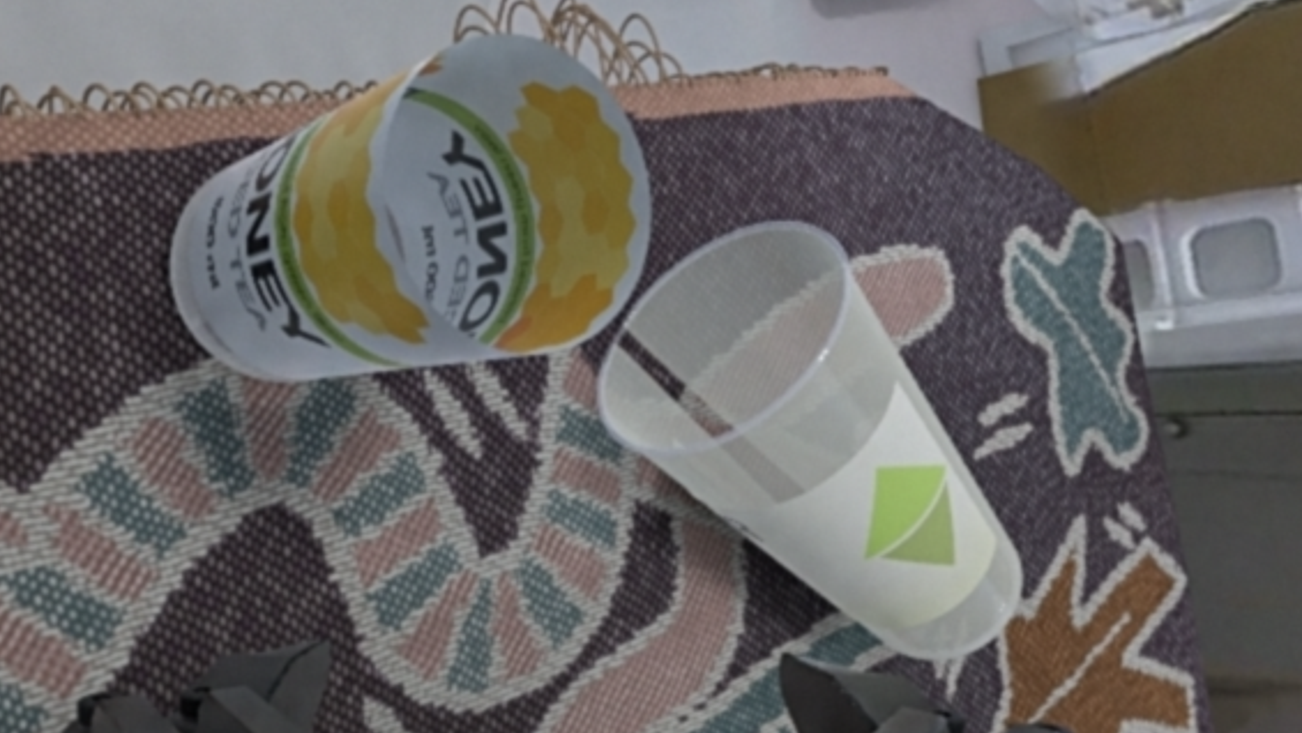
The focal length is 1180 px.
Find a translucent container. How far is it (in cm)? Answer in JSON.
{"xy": [890, 526], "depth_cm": 34.6}
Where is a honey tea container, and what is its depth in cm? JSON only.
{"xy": [379, 203], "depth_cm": 19.9}
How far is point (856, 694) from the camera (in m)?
0.183
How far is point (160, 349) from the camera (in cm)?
29.6
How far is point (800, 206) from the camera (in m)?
0.430
